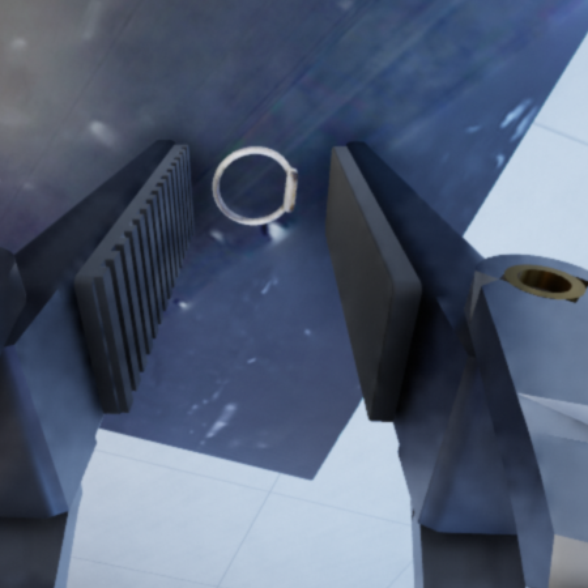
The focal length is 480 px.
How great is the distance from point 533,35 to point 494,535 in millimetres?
95

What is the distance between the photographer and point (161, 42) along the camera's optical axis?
0.317 feet

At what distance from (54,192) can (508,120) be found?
10.4 cm

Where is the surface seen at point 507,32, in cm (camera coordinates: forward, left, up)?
(10.0, -4.1, 5.1)

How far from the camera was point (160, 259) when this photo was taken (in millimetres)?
77

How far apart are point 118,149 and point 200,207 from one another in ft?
0.073

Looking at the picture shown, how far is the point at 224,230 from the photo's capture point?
117mm

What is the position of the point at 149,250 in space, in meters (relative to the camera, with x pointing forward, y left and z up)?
(0.071, 0.022, 0.007)

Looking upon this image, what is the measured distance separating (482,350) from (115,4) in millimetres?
96

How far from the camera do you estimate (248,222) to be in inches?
4.47

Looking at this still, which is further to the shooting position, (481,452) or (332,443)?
(332,443)

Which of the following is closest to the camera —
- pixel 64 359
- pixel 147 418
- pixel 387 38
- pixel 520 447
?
pixel 520 447

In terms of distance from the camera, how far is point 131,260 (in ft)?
0.199

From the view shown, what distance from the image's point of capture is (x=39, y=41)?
0.095m

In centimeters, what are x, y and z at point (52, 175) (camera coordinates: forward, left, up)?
(10.8, 5.7, 2.8)

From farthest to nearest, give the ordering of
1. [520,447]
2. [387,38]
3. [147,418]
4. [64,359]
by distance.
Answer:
[147,418] → [387,38] → [64,359] → [520,447]

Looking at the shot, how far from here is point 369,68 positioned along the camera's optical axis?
102 millimetres

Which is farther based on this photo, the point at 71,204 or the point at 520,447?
the point at 71,204

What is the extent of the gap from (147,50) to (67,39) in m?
0.016

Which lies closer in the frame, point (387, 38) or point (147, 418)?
point (387, 38)

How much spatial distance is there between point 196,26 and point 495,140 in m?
0.068

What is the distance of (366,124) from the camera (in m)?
0.107

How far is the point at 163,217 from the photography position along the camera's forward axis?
0.080 meters
